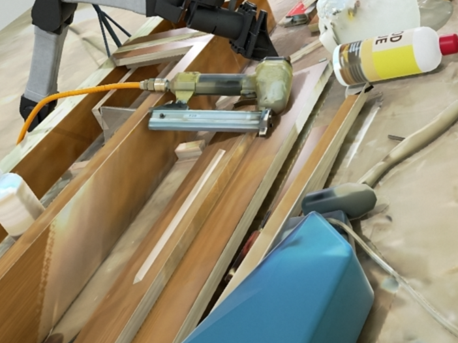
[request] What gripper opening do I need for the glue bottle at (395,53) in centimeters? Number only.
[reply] 7.5
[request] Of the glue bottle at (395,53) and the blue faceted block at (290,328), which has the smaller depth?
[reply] blue faceted block
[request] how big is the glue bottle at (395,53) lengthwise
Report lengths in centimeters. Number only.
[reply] 18.3
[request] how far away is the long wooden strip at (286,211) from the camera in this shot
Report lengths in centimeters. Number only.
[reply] 90.8
